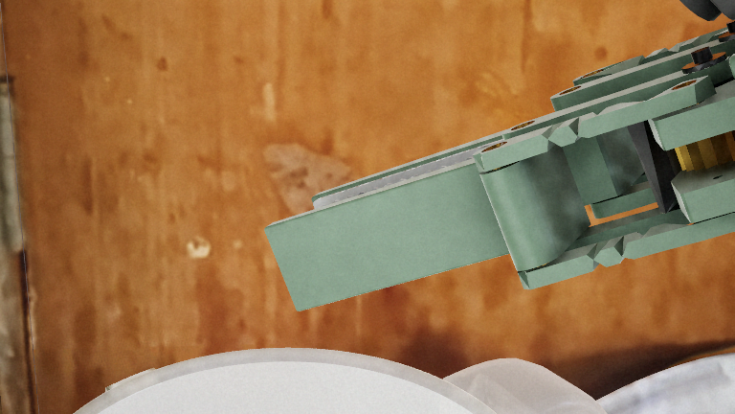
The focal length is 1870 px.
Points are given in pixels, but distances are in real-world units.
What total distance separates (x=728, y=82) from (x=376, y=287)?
0.347ft

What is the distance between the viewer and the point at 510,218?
1.375ft

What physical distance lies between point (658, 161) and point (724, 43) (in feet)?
0.14

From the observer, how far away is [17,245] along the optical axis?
1019 millimetres

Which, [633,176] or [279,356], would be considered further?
[279,356]

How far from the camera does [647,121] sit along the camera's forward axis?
0.42 m

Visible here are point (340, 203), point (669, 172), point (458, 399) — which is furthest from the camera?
point (458, 399)

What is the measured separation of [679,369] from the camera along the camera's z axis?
106.0 centimetres

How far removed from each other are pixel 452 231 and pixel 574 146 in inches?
1.61

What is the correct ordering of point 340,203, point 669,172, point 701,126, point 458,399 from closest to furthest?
point 701,126, point 669,172, point 340,203, point 458,399

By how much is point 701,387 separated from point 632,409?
0.165 ft

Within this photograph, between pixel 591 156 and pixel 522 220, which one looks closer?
pixel 522 220

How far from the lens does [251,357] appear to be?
564mm

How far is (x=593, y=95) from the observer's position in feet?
1.52

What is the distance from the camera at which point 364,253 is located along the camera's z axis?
1.527ft

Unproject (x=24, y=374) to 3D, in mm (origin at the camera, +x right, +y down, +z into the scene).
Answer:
(-194, 95, 1058)

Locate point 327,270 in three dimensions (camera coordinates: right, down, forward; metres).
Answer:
(-0.010, 0.016, 0.472)

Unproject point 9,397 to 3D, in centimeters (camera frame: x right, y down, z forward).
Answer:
(-20.4, 10.8, 106.4)

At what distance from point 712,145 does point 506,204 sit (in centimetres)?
4.7

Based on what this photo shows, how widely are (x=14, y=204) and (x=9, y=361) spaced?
0.10 metres

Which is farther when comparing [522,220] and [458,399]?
[458,399]

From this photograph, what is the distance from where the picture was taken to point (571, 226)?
1.422ft

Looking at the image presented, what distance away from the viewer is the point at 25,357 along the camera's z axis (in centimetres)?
105.3
